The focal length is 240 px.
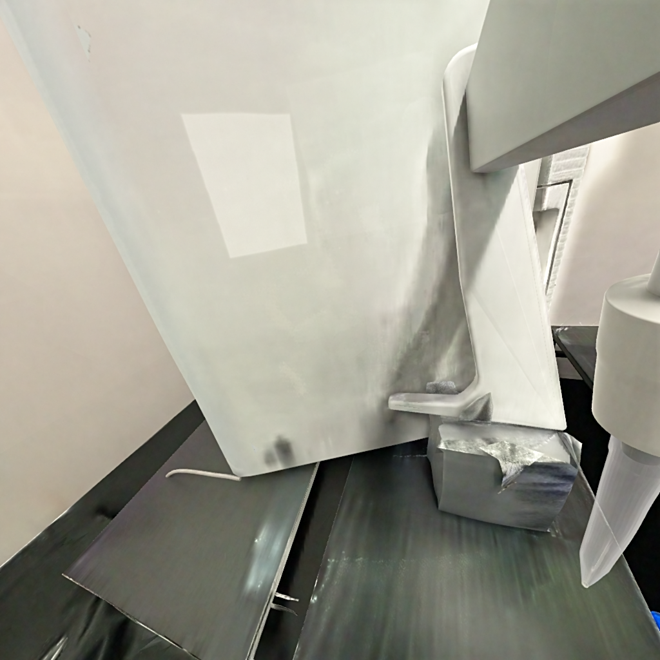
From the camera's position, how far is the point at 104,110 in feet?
0.492

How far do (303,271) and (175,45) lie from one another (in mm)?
149

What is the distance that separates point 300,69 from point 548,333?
25.1 centimetres

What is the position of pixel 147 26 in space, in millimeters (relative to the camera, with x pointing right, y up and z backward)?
(-104, 173, -138)

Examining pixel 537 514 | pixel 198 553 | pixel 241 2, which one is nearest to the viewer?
pixel 241 2

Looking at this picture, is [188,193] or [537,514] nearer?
[188,193]

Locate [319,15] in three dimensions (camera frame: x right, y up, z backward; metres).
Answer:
(-0.006, 0.188, -0.145)

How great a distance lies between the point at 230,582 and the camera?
0.249 meters

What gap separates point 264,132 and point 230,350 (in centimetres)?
17.2

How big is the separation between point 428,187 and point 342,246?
0.080m

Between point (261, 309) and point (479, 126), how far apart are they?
0.590ft

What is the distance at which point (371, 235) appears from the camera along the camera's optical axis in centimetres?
19.8

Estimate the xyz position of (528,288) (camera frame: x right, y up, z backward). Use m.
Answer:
(0.144, 0.030, -0.175)

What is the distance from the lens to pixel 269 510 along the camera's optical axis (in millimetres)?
305

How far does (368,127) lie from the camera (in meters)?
0.169

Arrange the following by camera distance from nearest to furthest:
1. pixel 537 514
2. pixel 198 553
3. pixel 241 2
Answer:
pixel 241 2, pixel 537 514, pixel 198 553

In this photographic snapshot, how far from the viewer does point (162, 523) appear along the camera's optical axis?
0.314 metres

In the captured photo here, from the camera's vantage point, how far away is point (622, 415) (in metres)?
0.084

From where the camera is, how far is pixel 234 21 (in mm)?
141

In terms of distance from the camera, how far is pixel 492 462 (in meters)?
0.211

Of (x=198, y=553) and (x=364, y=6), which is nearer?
(x=364, y=6)

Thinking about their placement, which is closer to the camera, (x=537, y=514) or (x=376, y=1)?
(x=376, y=1)

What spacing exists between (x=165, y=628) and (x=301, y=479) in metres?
0.173
